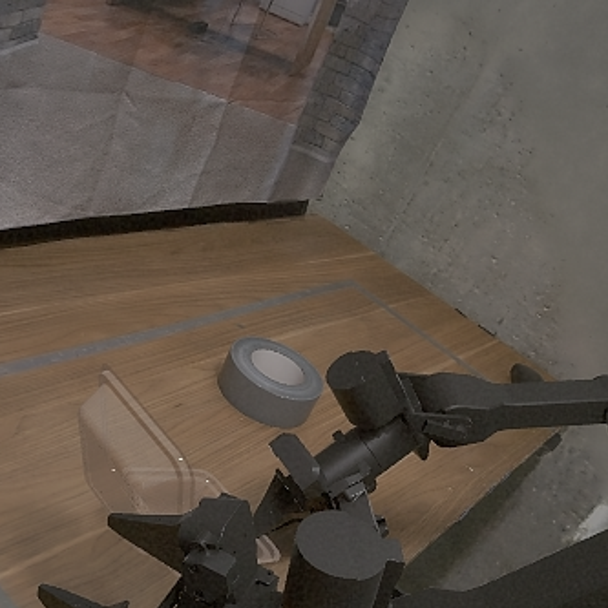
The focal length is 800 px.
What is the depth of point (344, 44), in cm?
149.0
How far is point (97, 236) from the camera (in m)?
1.31
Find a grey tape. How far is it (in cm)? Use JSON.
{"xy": [265, 378], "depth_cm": 106.2}
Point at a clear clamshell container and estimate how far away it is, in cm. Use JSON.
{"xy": [110, 439], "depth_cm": 62.3}
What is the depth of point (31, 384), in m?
0.93
